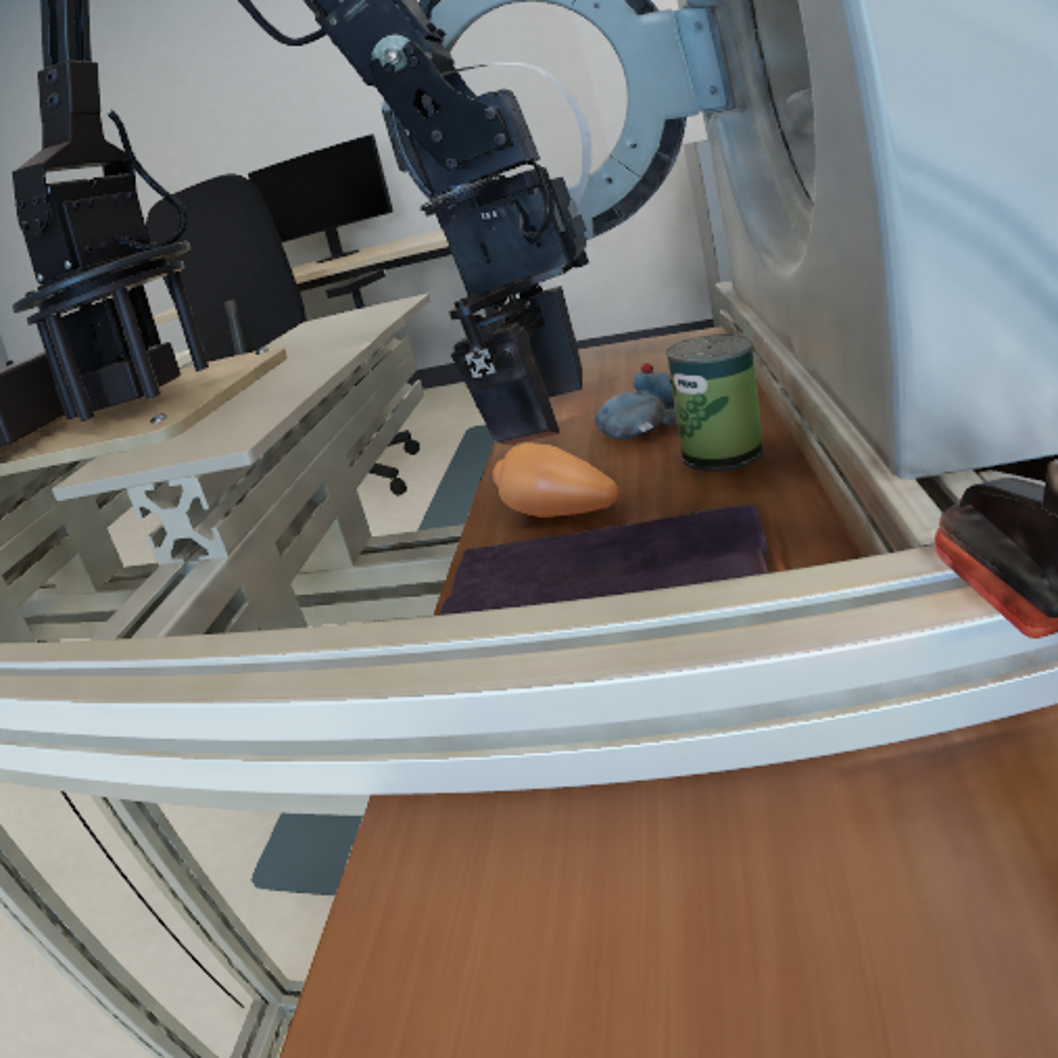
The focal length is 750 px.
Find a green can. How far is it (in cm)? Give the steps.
Location: (708, 403)
Edge pixels: (674, 407), (757, 399)
Size in pixels = sqrt((757 - 674)**2 + (407 - 399)**2) = 83 px
Real size ~ 4.1 cm
Distance from the camera = focal length * real size / size in pixels = 750 * 4.1 / 83 = 37.0 cm
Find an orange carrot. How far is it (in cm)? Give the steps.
Location: (539, 493)
Edge pixels: (492, 475), (617, 489)
Size in pixels = sqrt((617 - 492)**2 + (489 - 475)**2) = 126 px
Real size ~ 5.8 cm
Distance from the camera = focal length * real size / size in pixels = 750 * 5.8 / 126 = 34.5 cm
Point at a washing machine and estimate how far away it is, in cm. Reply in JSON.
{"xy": [921, 278], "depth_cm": 19.3}
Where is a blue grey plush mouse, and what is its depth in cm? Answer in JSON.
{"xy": [652, 393], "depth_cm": 42.7}
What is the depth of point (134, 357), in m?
0.337
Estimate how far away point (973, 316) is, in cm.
19.4
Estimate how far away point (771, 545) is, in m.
0.278
